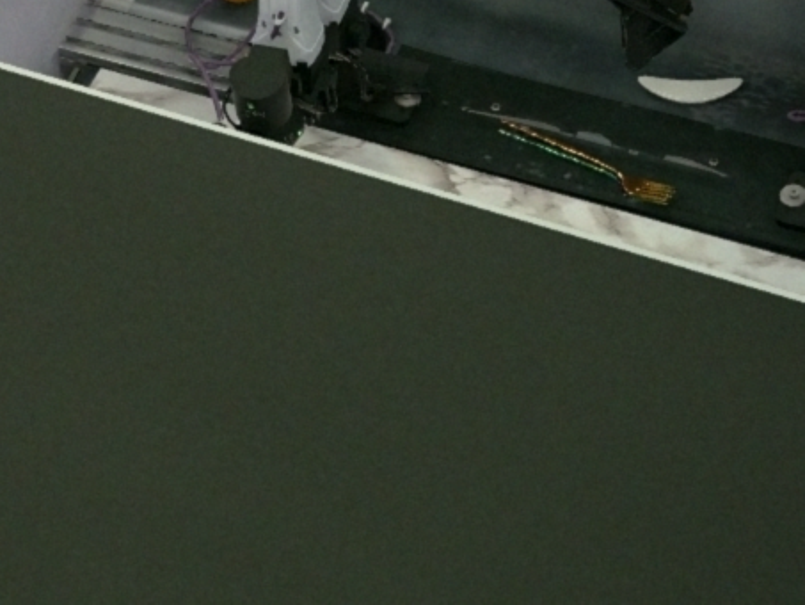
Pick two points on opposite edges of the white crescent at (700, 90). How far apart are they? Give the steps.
Physical span ≈ 8.8 cm
Endpoints: (648, 89), (731, 91)
Span in the image = √((731 - 648)² + (91 - 89)²) = 83 px
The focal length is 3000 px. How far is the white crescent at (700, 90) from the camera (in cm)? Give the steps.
Distance from the camera = focal length × physical span / span in the image = 3000 × 8.8 / 83 = 318.1 cm
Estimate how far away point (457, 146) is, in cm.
322.4
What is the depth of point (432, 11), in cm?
335.3
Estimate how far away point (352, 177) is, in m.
2.017
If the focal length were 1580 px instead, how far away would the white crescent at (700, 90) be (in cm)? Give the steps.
Distance from the camera = focal length × physical span / span in the image = 1580 × 8.8 / 83 = 167.5 cm
